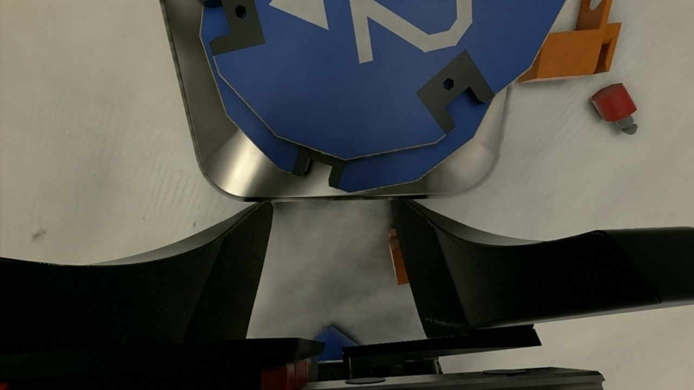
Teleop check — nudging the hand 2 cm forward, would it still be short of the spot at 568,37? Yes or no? yes
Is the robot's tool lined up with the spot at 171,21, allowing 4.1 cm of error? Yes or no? no
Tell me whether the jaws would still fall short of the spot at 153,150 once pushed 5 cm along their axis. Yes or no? no
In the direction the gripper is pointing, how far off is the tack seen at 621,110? 1.7 cm forward.
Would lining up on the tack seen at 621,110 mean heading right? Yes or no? yes
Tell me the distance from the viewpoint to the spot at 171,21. It's roughly 8.8 cm from the lens.
